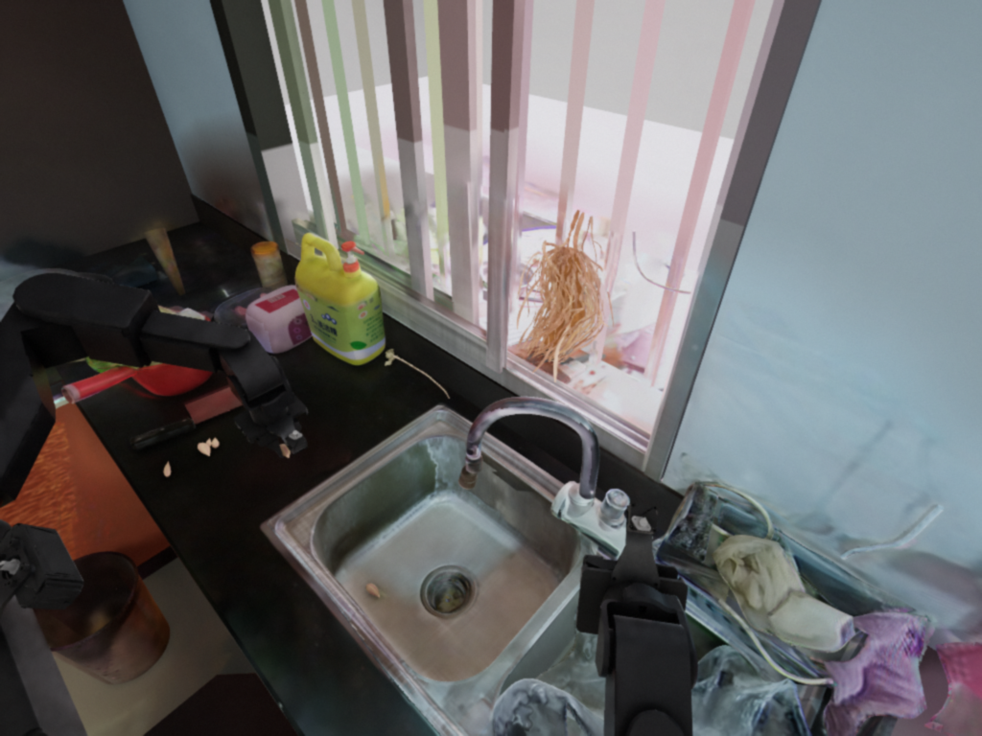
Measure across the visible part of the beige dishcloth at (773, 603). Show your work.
True span: about 8.4 cm
Endpoints: (751, 625), (799, 578)
Apparent span = sqrt((799 - 751)^2 + (625 - 578)^2) = 67 px
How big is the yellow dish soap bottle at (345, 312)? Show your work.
True span: about 28.9 cm
Endpoints: (320, 236), (363, 364)
Apparent span = sqrt((363 - 320)^2 + (364 - 236)^2) = 135 px
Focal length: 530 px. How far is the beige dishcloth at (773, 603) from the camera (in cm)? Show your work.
Distance from the camera = focal length * true span / apparent span = 530 * 8.4 / 67 = 66.4 cm
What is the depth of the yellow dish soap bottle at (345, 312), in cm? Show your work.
Distance from the camera = focal length * true span / apparent span = 530 * 28.9 / 135 = 113.5 cm
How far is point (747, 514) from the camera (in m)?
0.74
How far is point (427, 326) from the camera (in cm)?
112.0
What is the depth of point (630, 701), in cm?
40.5
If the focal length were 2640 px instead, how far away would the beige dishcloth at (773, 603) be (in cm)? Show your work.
Distance from the camera = focal length * true span / apparent span = 2640 * 8.4 / 67 = 331.0 cm
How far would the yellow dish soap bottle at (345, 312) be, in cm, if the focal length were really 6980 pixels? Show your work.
Distance from the camera = focal length * true span / apparent span = 6980 * 28.9 / 135 = 1494.2 cm
